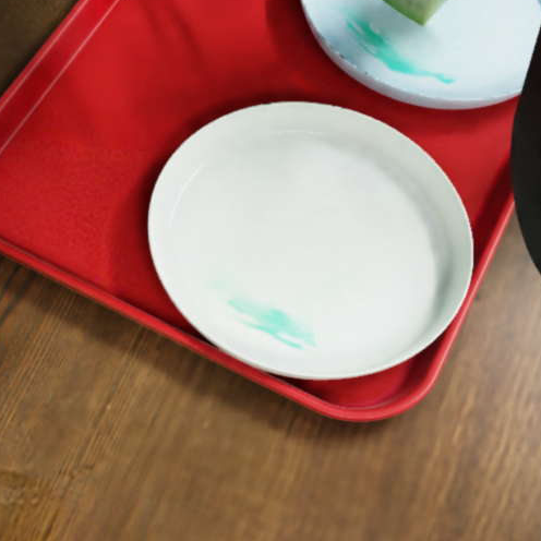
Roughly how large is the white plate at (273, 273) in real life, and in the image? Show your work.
Real size ≈ 18.4 cm
Edges: (148, 240), (472, 240)
Size in the image = 472 − 148 = 324 px
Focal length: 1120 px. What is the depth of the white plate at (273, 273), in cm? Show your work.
Distance = focal length × real size / size in the image = 1120 × 18.4 / 324 = 63.6 cm
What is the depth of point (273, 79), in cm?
71.7
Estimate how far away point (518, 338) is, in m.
0.63
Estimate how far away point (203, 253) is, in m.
0.64
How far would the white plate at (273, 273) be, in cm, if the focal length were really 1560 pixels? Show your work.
Distance = focal length × real size / size in the image = 1560 × 18.4 / 324 = 88.6 cm
